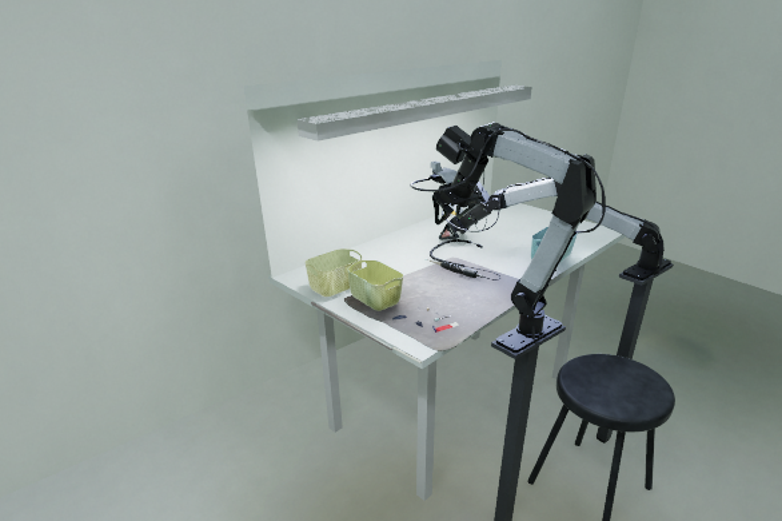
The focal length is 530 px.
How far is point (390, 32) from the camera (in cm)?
216.0
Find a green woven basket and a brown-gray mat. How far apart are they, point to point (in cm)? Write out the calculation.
Green woven basket: pixel (378, 295), depth ≈ 146.7 cm
Brown-gray mat: pixel (451, 287), depth ≈ 163.7 cm
Offset in the image plane ≈ 21.7 cm
Depth offset = 163.7 − 146.7 = 17.0 cm
Distance = √(offset in the image plane² + depth offset²) = √(21.7² + 17.0²) = 27.6 cm
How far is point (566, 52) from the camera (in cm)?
295.0
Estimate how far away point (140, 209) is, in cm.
178.9
